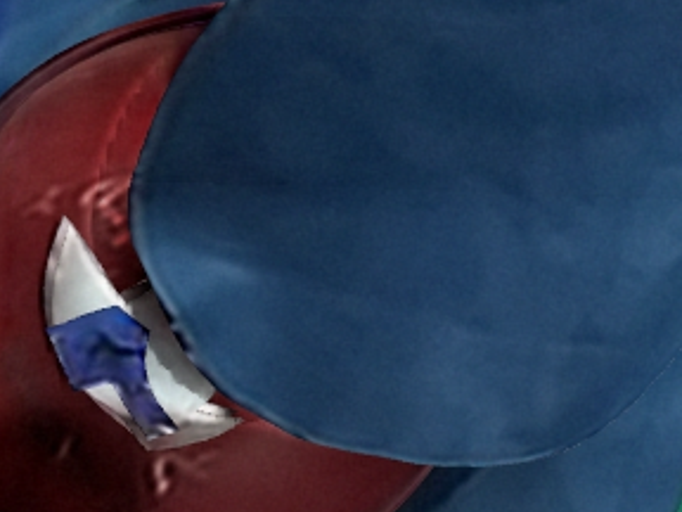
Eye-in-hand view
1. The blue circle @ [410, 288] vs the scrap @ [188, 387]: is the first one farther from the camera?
no
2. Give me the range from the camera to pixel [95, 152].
13.2 cm, roughly.
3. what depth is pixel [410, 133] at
The camera is 11.0 cm from pixel [410, 133].
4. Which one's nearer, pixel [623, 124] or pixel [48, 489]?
Closer: pixel [623, 124]
